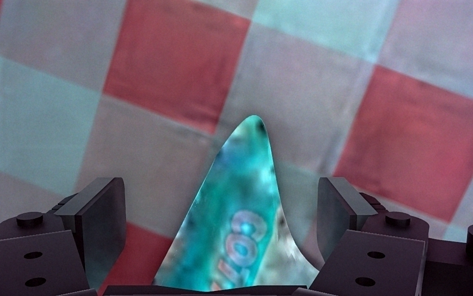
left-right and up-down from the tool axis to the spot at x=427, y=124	64 mm right / 25 mm up
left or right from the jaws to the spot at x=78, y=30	Left
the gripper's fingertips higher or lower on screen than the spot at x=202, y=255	Higher
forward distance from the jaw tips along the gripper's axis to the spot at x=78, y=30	26 mm
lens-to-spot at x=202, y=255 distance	149 mm
